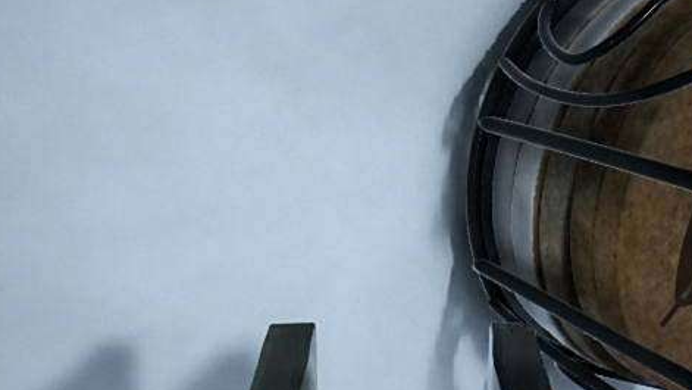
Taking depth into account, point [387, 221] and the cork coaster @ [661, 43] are 2.9in apart.
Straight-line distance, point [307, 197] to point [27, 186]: 2.3in.
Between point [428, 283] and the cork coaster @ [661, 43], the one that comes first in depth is the cork coaster @ [661, 43].
